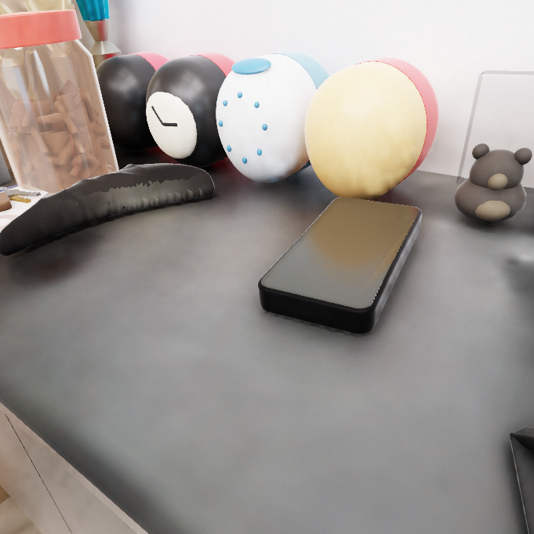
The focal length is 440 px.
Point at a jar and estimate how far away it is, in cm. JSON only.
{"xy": [56, 78], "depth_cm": 42.1}
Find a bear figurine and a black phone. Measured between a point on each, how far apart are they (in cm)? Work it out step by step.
Bear figurine: at (492, 189), depth: about 34.2 cm
Black phone: at (372, 245), depth: about 30.7 cm
Gap in the image plane: about 11.3 cm
Depth gap = 34.2 - 30.7 = 3.5 cm
Straight-line distance = sqrt(gap in the image plane^2 + depth gap^2) = sqrt(11.3^2 + 3.5^2) = 11.8 cm
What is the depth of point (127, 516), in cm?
18.1
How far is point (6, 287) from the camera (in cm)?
33.6
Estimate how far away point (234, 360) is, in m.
0.25
